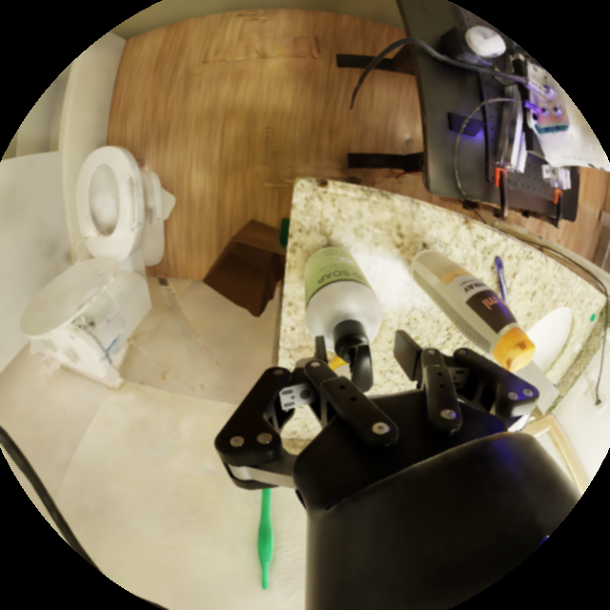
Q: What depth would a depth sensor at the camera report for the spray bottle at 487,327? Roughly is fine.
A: About 6in.
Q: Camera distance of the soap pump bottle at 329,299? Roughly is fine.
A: 7in or so.
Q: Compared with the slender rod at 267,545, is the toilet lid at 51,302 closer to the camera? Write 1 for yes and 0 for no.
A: 0
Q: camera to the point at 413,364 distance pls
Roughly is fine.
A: About 5in.
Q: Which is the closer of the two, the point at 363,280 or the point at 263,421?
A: That's the point at 263,421.
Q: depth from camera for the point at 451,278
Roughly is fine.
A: Its depth is about 8in.
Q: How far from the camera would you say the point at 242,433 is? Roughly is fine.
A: That's 3in.
